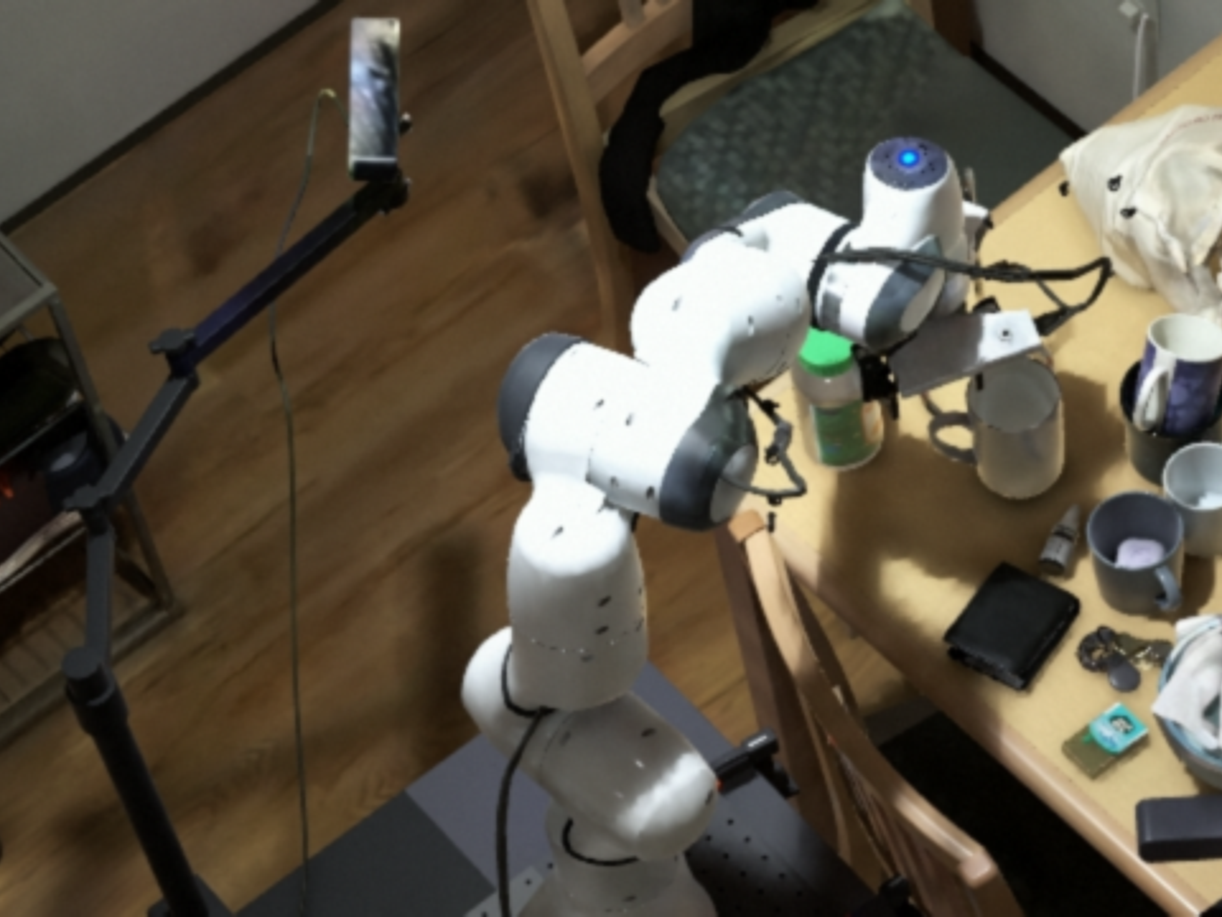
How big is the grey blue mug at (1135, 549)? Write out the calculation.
Real span ≈ 11.5 cm
Edges: (1135, 492), (1135, 615)
Apparent span = 615 − 492 = 123 px
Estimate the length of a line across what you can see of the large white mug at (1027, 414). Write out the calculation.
Real span ≈ 11.1 cm
Edges: (977, 465), (1058, 384)
Apparent span = √((1058 − 977)² + (465 − 384)²) = 115 px
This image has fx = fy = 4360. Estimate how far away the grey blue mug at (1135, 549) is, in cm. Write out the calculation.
Depth = focal length × real span / apparent span = 4360 × 11.5 / 123 = 407.6 cm
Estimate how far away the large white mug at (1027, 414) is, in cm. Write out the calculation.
Depth = focal length × real span / apparent span = 4360 × 11.1 / 115 = 420.8 cm
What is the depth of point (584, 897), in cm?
377.7
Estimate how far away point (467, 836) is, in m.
4.05
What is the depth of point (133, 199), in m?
5.51
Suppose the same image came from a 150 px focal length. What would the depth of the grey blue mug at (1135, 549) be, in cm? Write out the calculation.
Depth = focal length × real span / apparent span = 150 × 11.5 / 123 = 14.0 cm
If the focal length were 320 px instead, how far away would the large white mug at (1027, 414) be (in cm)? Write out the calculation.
Depth = focal length × real span / apparent span = 320 × 11.1 / 115 = 30.9 cm
